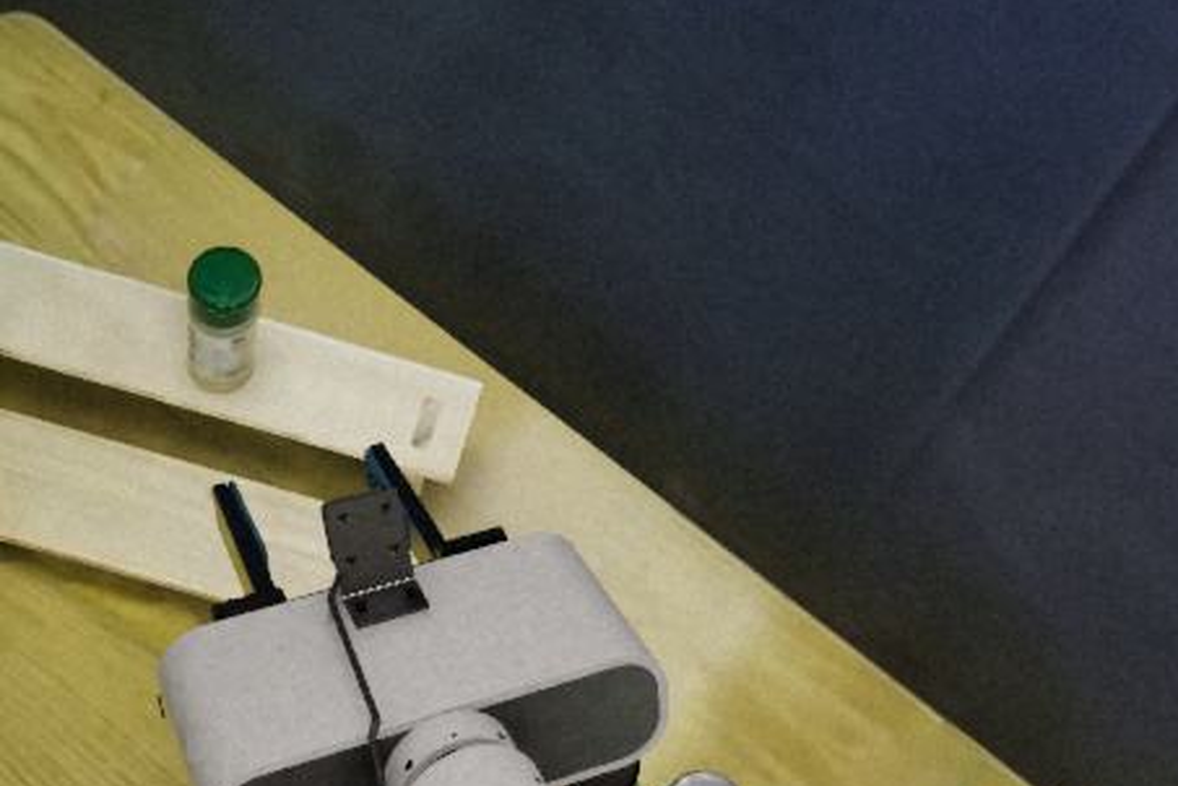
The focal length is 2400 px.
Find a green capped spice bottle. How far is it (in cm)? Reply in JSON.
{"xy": [227, 365], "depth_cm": 120.8}
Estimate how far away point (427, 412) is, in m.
1.259
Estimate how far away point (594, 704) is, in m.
0.842
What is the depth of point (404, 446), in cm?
124.6
